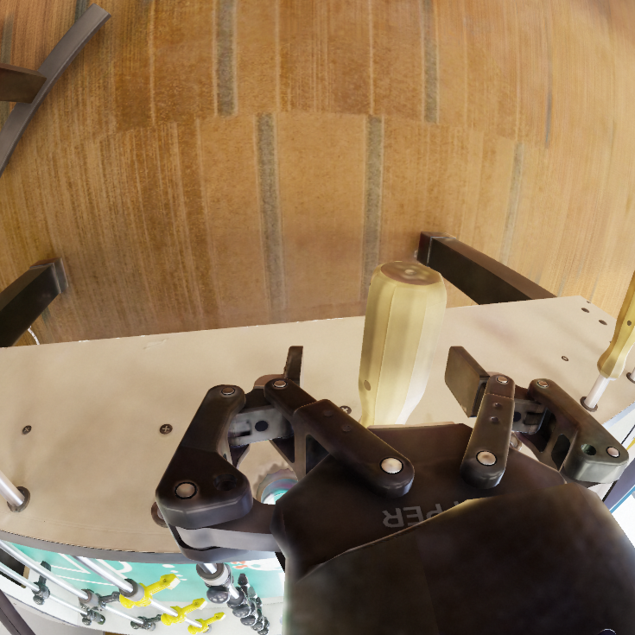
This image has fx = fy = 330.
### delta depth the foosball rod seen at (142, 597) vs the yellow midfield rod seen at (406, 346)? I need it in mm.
155 millimeters

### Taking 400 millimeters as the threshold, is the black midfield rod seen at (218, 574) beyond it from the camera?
no

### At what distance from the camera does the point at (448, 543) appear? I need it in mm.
34 millimeters

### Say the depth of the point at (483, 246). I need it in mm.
1128 millimeters

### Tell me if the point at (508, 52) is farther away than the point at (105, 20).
yes

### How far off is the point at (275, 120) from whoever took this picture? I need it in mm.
772 millimeters

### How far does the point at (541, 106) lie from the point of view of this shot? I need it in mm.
872 millimeters

